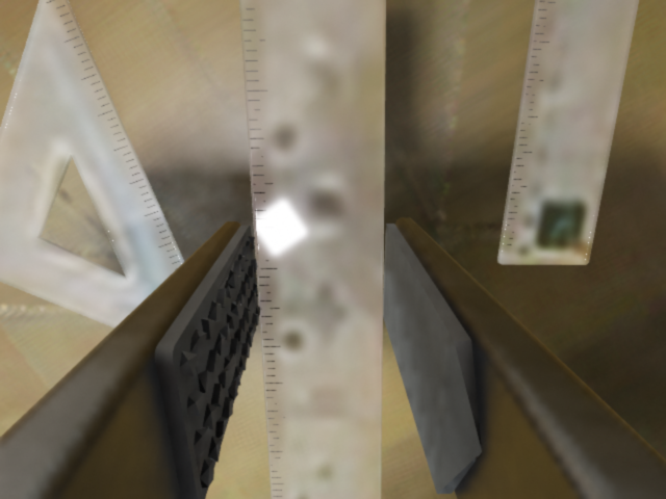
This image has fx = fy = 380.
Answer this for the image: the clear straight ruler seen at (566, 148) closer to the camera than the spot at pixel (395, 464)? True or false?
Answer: true
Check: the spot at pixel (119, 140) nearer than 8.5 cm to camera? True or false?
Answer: false
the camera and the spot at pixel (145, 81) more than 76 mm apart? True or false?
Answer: true
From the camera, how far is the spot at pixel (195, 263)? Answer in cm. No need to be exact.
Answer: 6 cm
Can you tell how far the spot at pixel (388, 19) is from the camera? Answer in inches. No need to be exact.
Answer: 4 in
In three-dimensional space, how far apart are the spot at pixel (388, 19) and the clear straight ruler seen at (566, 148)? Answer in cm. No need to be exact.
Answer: 6 cm
